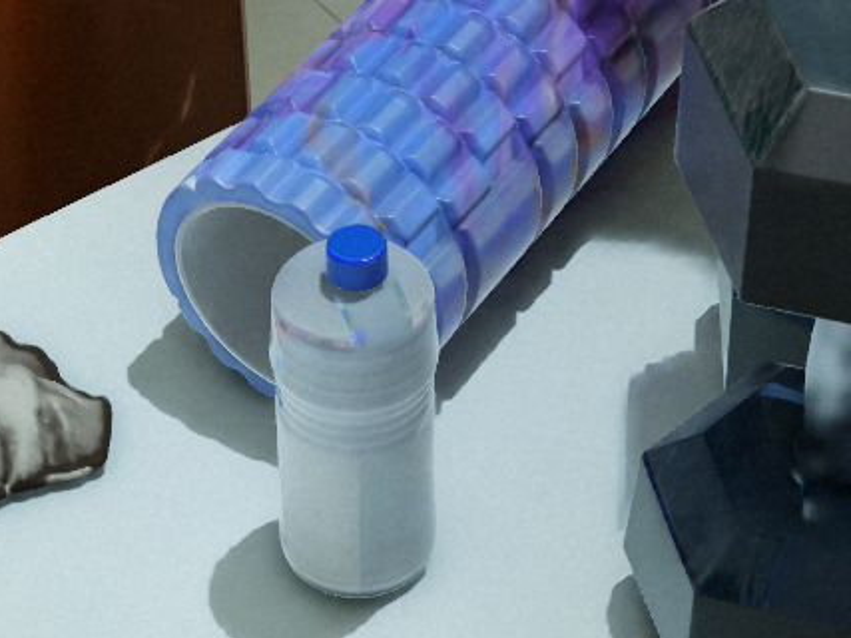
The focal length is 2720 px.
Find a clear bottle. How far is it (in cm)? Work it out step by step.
Pixel: (349, 365)
Edge pixels: (277, 418), (434, 418)
Span in the image = 434 - 277 = 157 px
Real span ~ 6.4 cm
Distance from the camera = focal length * real span / span in the image = 2720 * 6.4 / 157 = 110.9 cm
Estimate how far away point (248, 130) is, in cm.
120.1
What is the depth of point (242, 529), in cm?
119.4
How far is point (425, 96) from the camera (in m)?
1.19
